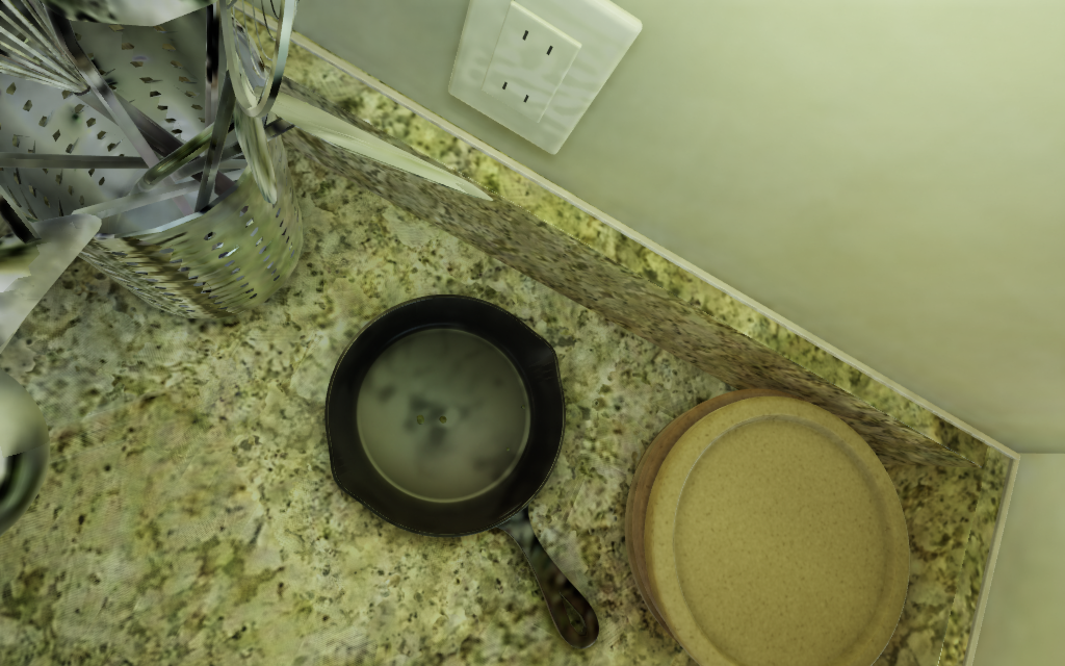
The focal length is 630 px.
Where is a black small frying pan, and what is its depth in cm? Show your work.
Pixel: (448, 456)
Edge pixels: (349, 495), (556, 464)
Size in pixels = sqrt((556 - 349)**2 + (495 - 464)**2) = 209 px
Real size ~ 13.4 cm
Distance from the camera = focal length * real size / size in pixels = 630 * 13.4 / 209 = 40.4 cm
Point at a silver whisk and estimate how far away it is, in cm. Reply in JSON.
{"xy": [70, 79], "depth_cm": 27.4}
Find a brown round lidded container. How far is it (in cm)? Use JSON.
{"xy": [764, 511], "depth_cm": 41.8}
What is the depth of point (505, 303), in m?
0.472
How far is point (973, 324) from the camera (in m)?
0.336
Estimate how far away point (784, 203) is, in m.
0.314
